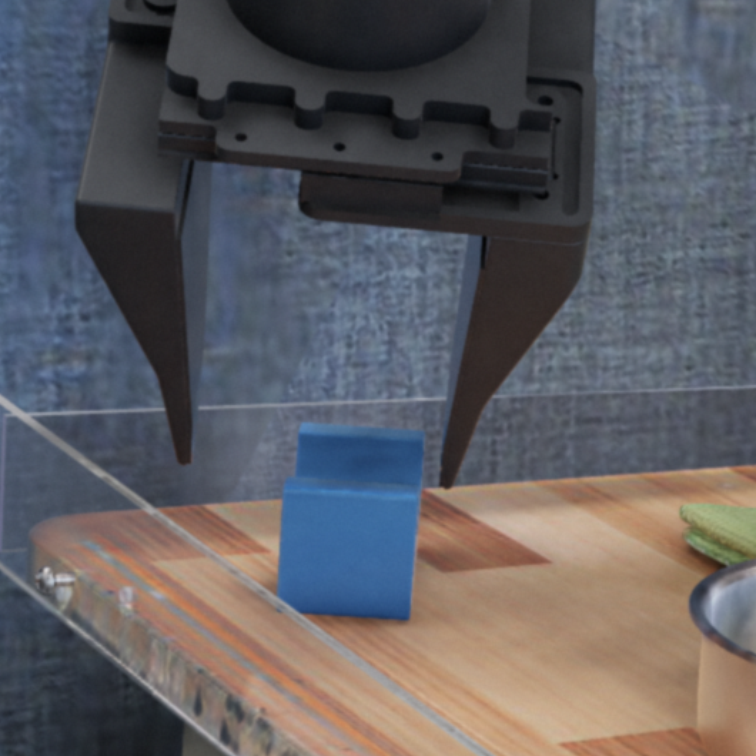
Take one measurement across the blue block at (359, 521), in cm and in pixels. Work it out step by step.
Actual span ≈ 3.0 cm
Opposite edges: (281, 516), (419, 526)
Apparent span = √((419 − 281)² + (526 − 516)²) = 138 px
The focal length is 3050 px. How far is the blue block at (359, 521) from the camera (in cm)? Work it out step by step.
Distance = focal length × actual span / apparent span = 3050 × 3.0 / 138 = 66.3 cm
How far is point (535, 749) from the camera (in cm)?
60.4
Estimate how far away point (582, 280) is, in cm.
87.2
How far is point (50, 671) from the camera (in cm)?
81.5
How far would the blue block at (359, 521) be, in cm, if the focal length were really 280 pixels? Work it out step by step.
Distance = focal length × actual span / apparent span = 280 × 3.0 / 138 = 6.1 cm
